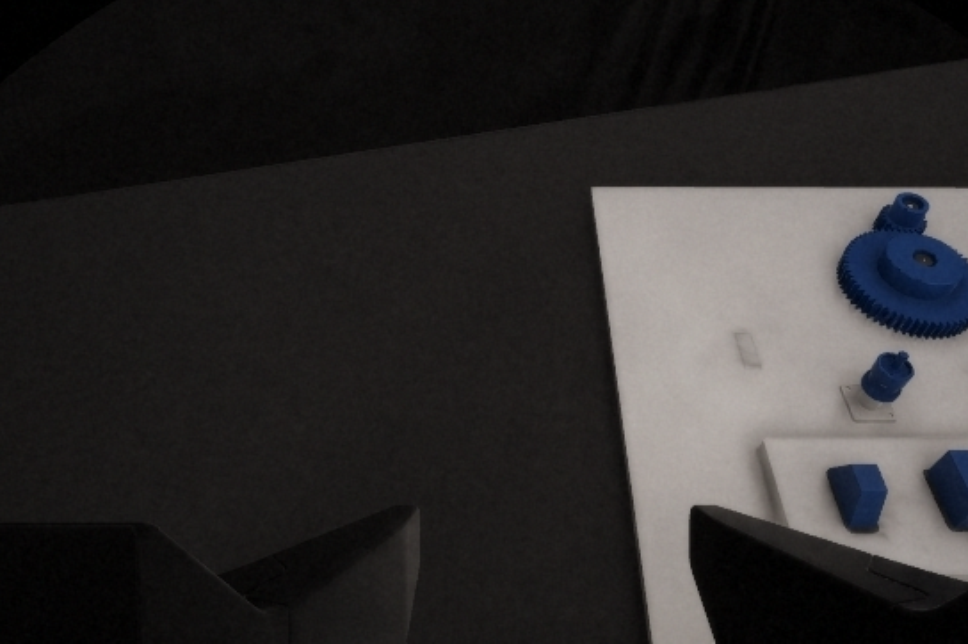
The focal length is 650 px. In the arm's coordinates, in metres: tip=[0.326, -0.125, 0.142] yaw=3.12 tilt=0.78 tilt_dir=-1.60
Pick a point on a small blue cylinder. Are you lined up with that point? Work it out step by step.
Small blue cylinder: at (881, 388)
Going straight down, the gripper lands: below the picture
Gap right in the picture ~ 0.136 m
Gap up in the picture ~ 0.098 m
Picture right, in the arm's axes = (cos(yaw), sin(yaw)) = (cos(3.12), sin(3.12)) = (-1.000, 0.022)
Picture up, in the arm's axes = (-sin(yaw), cos(yaw)) = (-0.022, -1.000)
Move = gap right * picture right + gap up * picture up = 0.136 * (-1.000, 0.022) + 0.098 * (-0.022, -1.000) = (-0.138, -0.095) m
New position = tip + move = (0.326, -0.125) + (-0.138, -0.095) = (0.188, -0.220) m
Distance to move = sqrt((-0.138)**2 + (-0.095)**2) = 0.168 m
Lined up (within 0.02 m)? 0.168 >= 0.02, so no
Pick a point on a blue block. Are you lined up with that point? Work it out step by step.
Blue block: at (862, 509)
Going straight down, the gripper lands: below the picture
Gap right in the picture ~ 0.111 m
Gap up in the picture ~ 0.050 m
Picture right, in the arm's axes = (cos(yaw), sin(yaw)) = (cos(3.12), sin(3.12)) = (-1.000, 0.022)
Picture up, in the arm's axes = (-sin(yaw), cos(yaw)) = (-0.022, -1.000)
Move = gap right * picture right + gap up * picture up = 0.111 * (-1.000, 0.022) + 0.050 * (-0.022, -1.000) = (-0.112, -0.048) m
New position = tip + move = (0.326, -0.125) + (-0.112, -0.048) = (0.214, -0.173) m
Distance to move = sqrt((-0.112)**2 + (-0.048)**2) = 0.122 m
Lined up (within 0.02 m)? 0.122 >= 0.02, so no
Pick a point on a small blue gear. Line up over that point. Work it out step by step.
Small blue gear: at (913, 219)
Going straight down, the gripper lands: below the picture
Gap right in the picture ~ 0.191 m
Gap up in the picture ~ 0.198 m
Picture right, in the arm's axes = (cos(yaw), sin(yaw)) = (cos(3.12), sin(3.12)) = (-1.000, 0.022)
Picture up, in the arm's axes = (-sin(yaw), cos(yaw)) = (-0.022, -1.000)
Move = gap right * picture right + gap up * picture up = 0.191 * (-1.000, 0.022) + 0.198 * (-0.022, -1.000) = (-0.195, -0.194) m
New position = tip + move = (0.326, -0.125) + (-0.195, -0.194) = (0.131, -0.319) m
Distance to move = sqrt((-0.195)**2 + (-0.194)**2) = 0.275 m
Lined up before moving (within 0.02 m)? 0.275 >= 0.02, so no
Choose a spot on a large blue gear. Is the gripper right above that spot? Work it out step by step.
Large blue gear: at (927, 312)
Going straight down, the gripper lands: below the picture
Gap right in the picture ~ 0.177 m
Gap up in the picture ~ 0.144 m
Picture right, in the arm's axes = (cos(yaw), sin(yaw)) = (cos(3.12), sin(3.12)) = (-1.000, 0.022)
Picture up, in the arm's axes = (-sin(yaw), cos(yaw)) = (-0.022, -1.000)
Move = gap right * picture right + gap up * picture up = 0.177 * (-1.000, 0.022) + 0.144 * (-0.022, -1.000) = (-0.180, -0.140) m
New position = tip + move = (0.326, -0.125) + (-0.180, -0.140) = (0.146, -0.265) m
Distance to move = sqrt((-0.180)**2 + (-0.140)**2) = 0.228 m
Lined up (within 0.02 m)? 0.228 >= 0.02, so no
